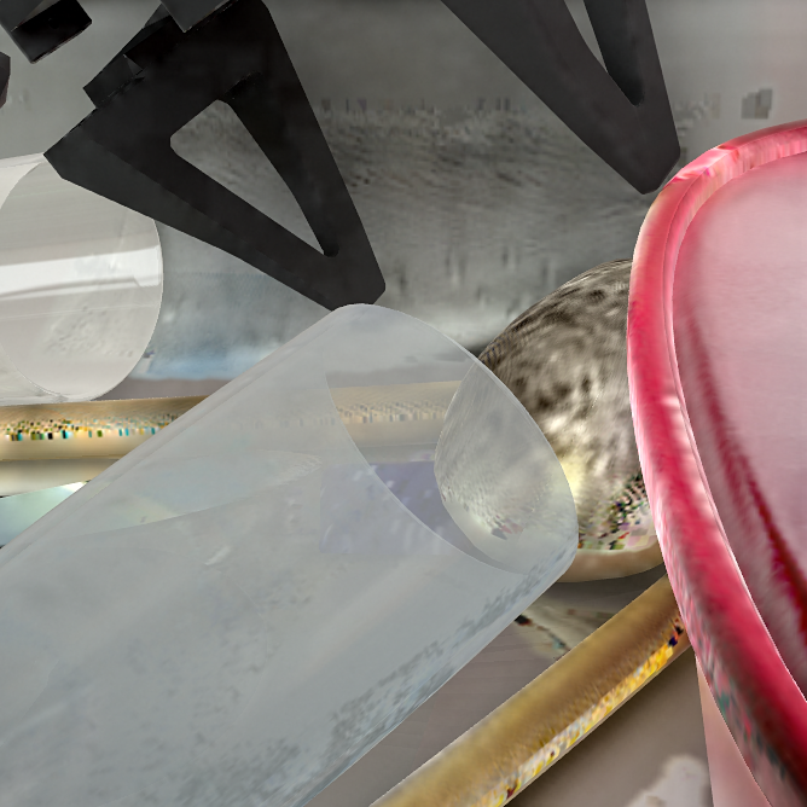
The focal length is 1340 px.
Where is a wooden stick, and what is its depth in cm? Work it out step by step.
Position in the image: (573, 715)
Edges: (519, 691), (567, 752)
Size in pixels = √((567 − 519)² + (752 − 691)²) = 78 px
Physical size ≈ 1.3 cm
Distance = focal length × physical size / size in pixels = 1340 × 1.3 / 78 = 22.3 cm
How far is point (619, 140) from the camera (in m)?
0.239
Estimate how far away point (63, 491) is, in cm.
32.3
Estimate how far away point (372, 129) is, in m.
0.368
